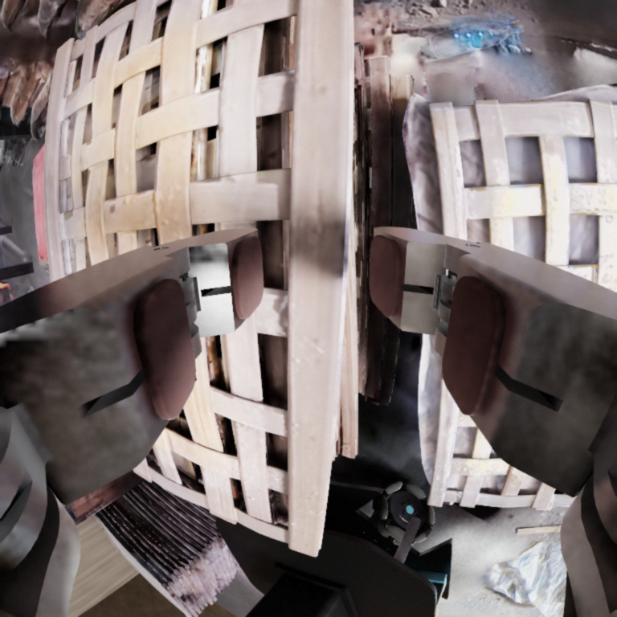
**Question:** What is the depth value of the woven lattice trays seen at (x=324, y=111), in mm? Number only.
**Answer:** 144

**Question:** how far behind pixel (x=529, y=259), depth-wise, is the blue clear bottle seen at (x=467, y=34), in mm? Number only.
**Answer:** 251

**Question:** Work out how far pixel (x=150, y=496) is from the camera's viewpoint. [mm] Number only.
**Answer:** 1096

**Question:** What depth does the camera see pixel (x=379, y=558) at, in mm? Number only.
**Answer:** 383

**Question:** Is pixel (x=449, y=416) less than 800 millimetres away from where the picture was taken? (yes/no)
**Answer:** Yes.

**Question:** At what distance from the camera does pixel (x=239, y=447) appear, in mm? Number only.
**Answer:** 243

**Question:** What's the camera depth reading for pixel (x=68, y=450), in mm? Number only.
**Answer:** 42

**Question:** Compute the depth of pixel (x=507, y=231) in camera coordinates. [mm] Number only.
**Answer:** 273

